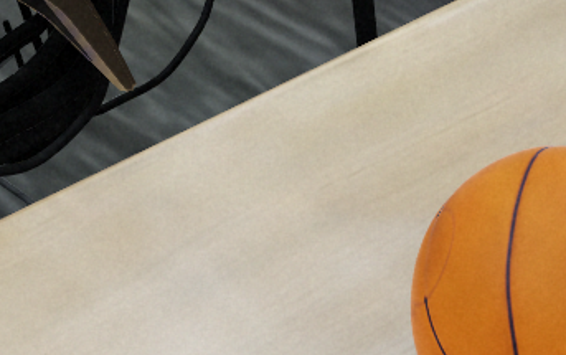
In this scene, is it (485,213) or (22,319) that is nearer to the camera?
(485,213)

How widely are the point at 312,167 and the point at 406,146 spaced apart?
33 mm

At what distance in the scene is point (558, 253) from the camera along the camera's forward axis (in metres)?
0.593

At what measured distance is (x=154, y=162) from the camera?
0.763 meters

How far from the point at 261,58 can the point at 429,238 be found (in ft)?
5.983

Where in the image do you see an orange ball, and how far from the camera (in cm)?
[558,298], 59.0 cm

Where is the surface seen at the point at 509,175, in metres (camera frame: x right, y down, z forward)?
(0.062, 0.000, 0.613)

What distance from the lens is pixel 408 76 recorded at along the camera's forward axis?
785 mm

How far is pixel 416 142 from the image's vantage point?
0.757 metres

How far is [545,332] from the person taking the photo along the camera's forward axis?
0.591 meters

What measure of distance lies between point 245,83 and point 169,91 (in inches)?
3.27

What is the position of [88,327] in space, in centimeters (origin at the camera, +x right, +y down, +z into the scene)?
(-6.2, 4.8, 70.3)

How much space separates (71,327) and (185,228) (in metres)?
0.056

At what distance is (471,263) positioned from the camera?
23.74 inches

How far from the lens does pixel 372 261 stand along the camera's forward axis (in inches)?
28.11

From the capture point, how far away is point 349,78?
0.788m
